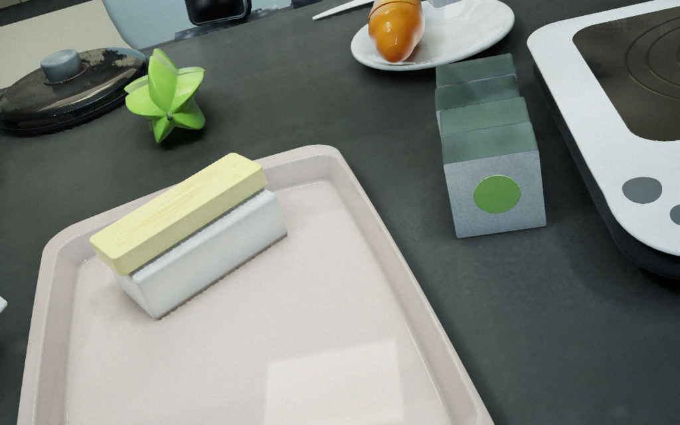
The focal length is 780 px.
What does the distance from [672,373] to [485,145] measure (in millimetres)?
109

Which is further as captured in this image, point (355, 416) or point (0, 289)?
point (0, 289)

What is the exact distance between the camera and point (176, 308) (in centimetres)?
32.4

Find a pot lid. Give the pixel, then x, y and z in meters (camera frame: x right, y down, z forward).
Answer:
(65, 102), at (-0.180, -0.072, 0.512)

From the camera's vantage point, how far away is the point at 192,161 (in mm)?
433

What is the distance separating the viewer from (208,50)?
0.572 metres

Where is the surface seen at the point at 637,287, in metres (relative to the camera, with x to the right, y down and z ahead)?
(0.105, 0.027, 0.276)

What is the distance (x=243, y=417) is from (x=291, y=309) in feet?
0.175

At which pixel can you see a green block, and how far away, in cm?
(482,119), 32.2 cm

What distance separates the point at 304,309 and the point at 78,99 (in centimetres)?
28.4

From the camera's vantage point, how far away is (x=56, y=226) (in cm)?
41.0

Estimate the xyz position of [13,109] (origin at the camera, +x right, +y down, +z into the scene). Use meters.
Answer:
(-0.219, -0.069, 0.523)

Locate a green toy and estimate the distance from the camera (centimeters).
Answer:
(151,103), 43.5 centimeters

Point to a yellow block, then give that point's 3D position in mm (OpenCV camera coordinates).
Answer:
(136,230), at (-83, 7, 317)

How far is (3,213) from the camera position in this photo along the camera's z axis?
43.6cm

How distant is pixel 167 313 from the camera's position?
323 mm

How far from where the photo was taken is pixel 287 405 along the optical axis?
0.871ft

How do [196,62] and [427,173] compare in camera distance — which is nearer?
[427,173]

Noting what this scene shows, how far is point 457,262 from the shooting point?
0.310 metres

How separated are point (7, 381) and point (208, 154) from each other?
16.9 cm

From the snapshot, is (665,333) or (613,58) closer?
(665,333)
